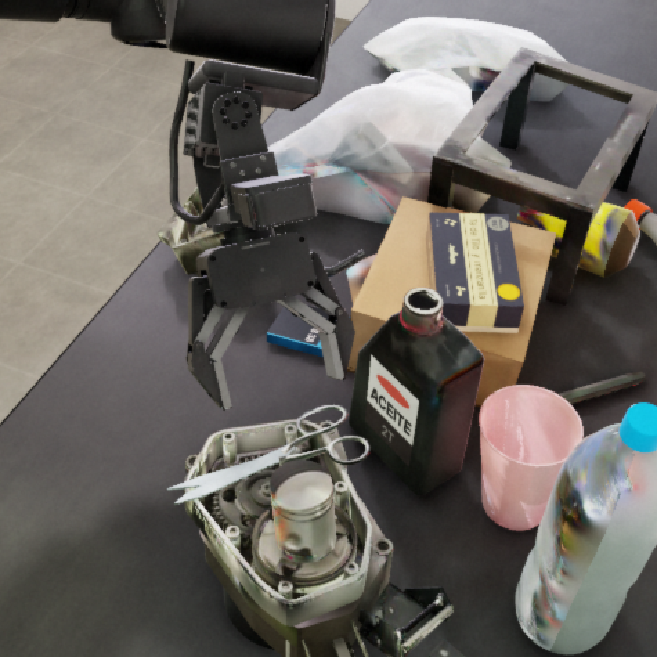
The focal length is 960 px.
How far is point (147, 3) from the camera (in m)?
0.91
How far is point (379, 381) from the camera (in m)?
0.92
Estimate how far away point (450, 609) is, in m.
0.75
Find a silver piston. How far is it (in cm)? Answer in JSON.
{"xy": [292, 513], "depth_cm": 71.4}
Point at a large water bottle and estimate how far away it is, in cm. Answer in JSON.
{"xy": [618, 527], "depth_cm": 69.0}
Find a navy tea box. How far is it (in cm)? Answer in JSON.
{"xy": [468, 255], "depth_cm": 105.2}
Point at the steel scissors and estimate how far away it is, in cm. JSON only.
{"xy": [204, 490], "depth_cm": 78.6}
